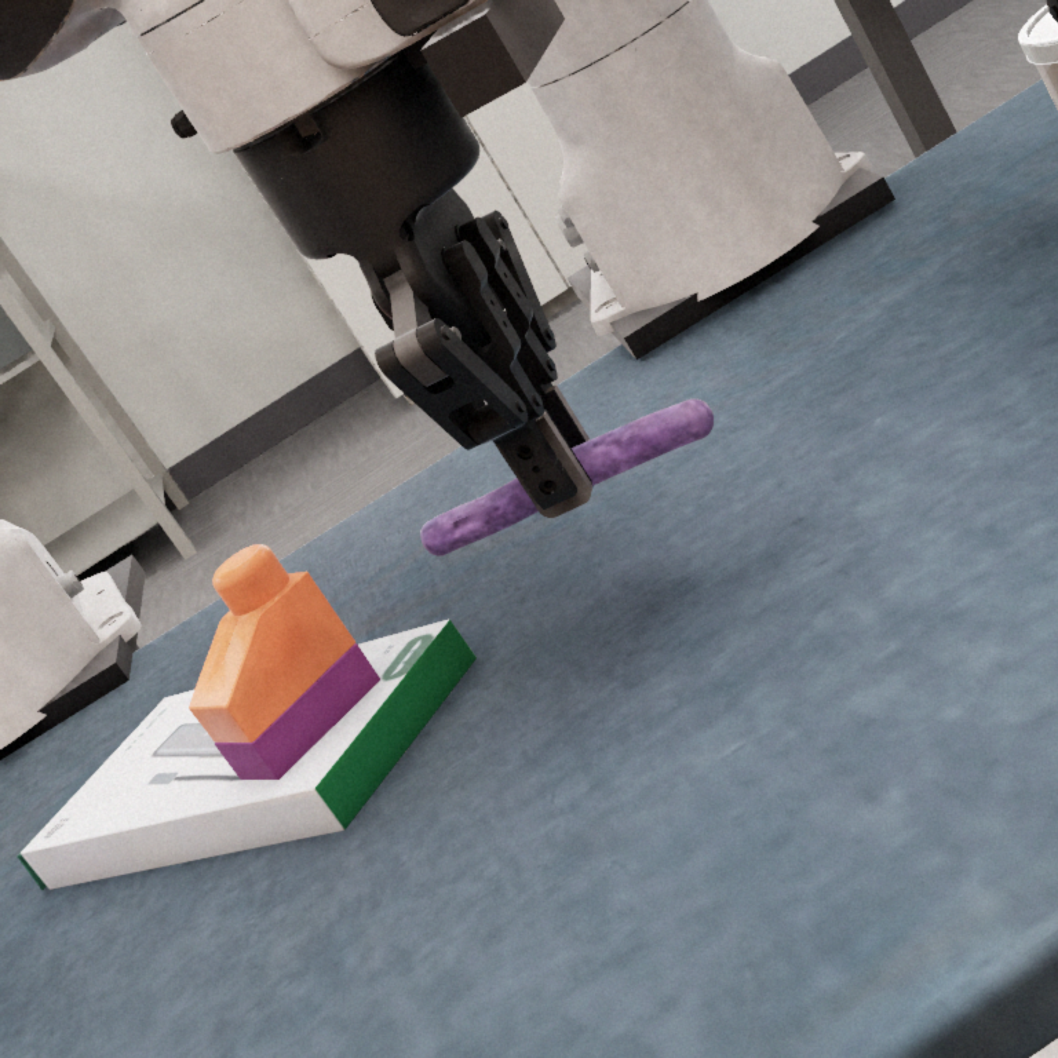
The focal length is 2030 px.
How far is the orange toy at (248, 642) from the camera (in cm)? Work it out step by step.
Actual size ~ 6.8 cm
Opposite edges: (191, 698), (312, 580)
Apparent size = sqrt((312 - 191)**2 + (698 - 580)**2) = 169 px
Distance from the camera = focal length * actual size / apparent size = 2030 * 6.8 / 169 = 81.7 cm
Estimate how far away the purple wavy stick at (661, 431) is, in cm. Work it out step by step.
Actual size ~ 5.4 cm
Opposite edges: (582, 466), (711, 410)
Apparent size = sqrt((711 - 582)**2 + (466 - 410)**2) = 141 px
Distance from the camera = focal length * actual size / apparent size = 2030 * 5.4 / 141 = 77.7 cm
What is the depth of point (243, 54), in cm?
65.8
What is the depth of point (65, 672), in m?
1.121
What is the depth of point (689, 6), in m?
1.096
